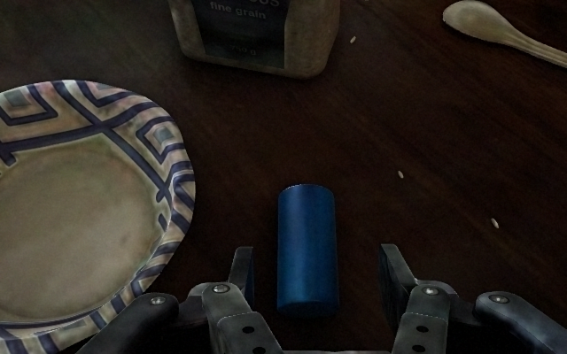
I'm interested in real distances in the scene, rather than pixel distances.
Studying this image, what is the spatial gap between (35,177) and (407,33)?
0.836 feet

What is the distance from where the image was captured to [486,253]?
0.856 feet

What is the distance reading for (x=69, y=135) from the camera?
284mm

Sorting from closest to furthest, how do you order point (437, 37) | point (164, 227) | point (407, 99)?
point (164, 227)
point (407, 99)
point (437, 37)

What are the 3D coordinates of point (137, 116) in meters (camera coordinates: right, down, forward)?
(-0.078, -0.033, 0.267)

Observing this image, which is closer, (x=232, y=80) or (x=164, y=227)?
(x=164, y=227)

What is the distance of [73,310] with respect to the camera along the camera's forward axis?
9.61 inches

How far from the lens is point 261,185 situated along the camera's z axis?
0.925 ft

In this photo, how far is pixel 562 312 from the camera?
245 mm

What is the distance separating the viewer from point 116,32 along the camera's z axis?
1.126ft

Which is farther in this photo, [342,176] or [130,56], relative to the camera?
[130,56]

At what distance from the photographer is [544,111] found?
0.308 meters

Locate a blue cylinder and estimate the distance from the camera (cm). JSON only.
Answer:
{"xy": [304, 276], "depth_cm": 22.4}

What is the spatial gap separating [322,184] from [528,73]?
0.525 feet

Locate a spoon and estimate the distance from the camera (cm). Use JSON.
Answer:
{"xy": [480, 22], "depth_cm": 34.6}

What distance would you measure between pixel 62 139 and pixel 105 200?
4.5 cm

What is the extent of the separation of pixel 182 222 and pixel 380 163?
0.401 ft

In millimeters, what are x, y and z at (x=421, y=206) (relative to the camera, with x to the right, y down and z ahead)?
(76, 16, 275)

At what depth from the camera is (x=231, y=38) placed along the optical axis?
0.972 ft
